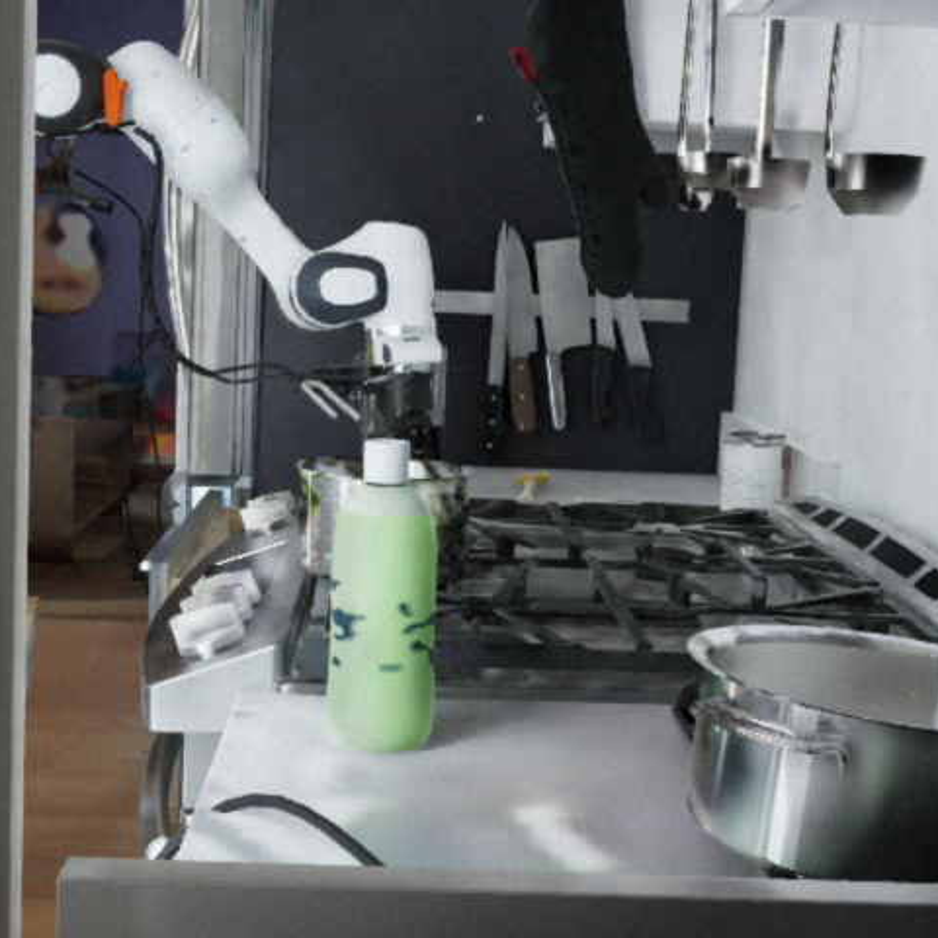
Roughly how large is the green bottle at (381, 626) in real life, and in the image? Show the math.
Actual span ≈ 20.6 cm
Edge pixels: (378, 752), (386, 439)
Apparent span = √((386 − 378)² + (752 − 439)²) = 313 px
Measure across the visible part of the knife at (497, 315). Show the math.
Actual span ≈ 36.9 cm
Edge pixels: (490, 456), (502, 219)
Apparent span = √((502 − 490)² + (456 − 219)²) = 237 px
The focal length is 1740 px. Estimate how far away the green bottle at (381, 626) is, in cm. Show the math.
Distance from the camera = focal length × actual span ÷ apparent span = 1740 × 20.6 ÷ 313 = 114.5 cm
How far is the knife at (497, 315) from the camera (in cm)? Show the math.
Distance from the camera = focal length × actual span ÷ apparent span = 1740 × 36.9 ÷ 237 = 270.9 cm
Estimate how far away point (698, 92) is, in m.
2.073
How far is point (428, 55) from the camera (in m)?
2.666
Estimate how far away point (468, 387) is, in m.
2.733
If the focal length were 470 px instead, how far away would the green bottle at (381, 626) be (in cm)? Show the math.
Distance from the camera = focal length × actual span ÷ apparent span = 470 × 20.6 ÷ 313 = 30.9 cm
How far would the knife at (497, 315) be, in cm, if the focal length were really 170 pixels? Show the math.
Distance from the camera = focal length × actual span ÷ apparent span = 170 × 36.9 ÷ 237 = 26.5 cm
